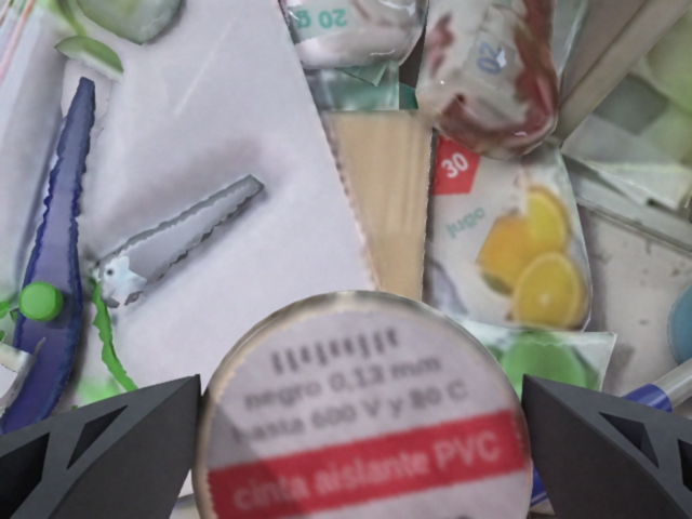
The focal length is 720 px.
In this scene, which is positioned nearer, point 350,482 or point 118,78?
point 350,482

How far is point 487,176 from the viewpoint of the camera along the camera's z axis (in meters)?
0.260

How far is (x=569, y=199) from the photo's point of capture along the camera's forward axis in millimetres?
263

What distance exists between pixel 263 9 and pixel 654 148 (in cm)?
16.2

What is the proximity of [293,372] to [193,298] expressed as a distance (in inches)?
5.77

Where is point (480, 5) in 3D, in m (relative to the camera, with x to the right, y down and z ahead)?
(0.047, -0.088, 0.249)

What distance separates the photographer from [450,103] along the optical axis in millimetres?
242

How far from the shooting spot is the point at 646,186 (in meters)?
0.288

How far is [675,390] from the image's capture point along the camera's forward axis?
255 millimetres

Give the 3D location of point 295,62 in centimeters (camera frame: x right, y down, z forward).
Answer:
(-1.8, -7.0, 25.6)

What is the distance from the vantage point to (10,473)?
0.279ft

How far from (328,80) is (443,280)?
0.286ft

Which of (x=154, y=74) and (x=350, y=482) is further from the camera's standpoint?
(x=154, y=74)

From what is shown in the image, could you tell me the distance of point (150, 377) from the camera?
25.5cm

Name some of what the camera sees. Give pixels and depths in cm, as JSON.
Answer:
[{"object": "candy packet", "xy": [465, 93], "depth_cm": 23.9}, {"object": "craft scissors", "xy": [55, 306], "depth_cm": 24.1}]

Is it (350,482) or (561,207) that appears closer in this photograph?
(350,482)

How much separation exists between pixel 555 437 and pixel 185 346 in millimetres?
172

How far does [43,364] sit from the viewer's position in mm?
246
